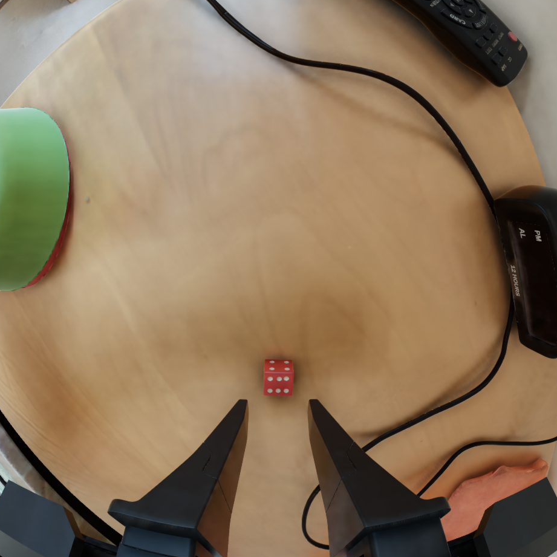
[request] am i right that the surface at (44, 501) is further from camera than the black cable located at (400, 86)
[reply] No
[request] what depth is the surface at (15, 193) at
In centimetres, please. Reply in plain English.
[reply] Along the camera's viewing axis, the surface at (15, 193) is 9.1 cm out.
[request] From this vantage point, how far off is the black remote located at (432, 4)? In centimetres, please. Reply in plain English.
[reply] The z-distance from the camera to the black remote located at (432, 4) is 8.7 cm.
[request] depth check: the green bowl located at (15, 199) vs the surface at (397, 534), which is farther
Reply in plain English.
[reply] Looking at the green bowl located at (15, 199) and the surface at (397, 534), the one further back is the green bowl located at (15, 199).
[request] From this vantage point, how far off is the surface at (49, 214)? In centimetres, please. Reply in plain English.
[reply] The camera sees the surface at (49, 214) at a depth of 11.6 cm.
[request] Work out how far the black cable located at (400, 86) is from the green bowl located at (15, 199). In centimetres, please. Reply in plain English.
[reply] Measured point to point, the black cable located at (400, 86) and the green bowl located at (15, 199) are 18.1 cm apart.
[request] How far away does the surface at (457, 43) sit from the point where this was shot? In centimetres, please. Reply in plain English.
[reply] In camera coordinates, the surface at (457, 43) has a depth of 9.8 cm.
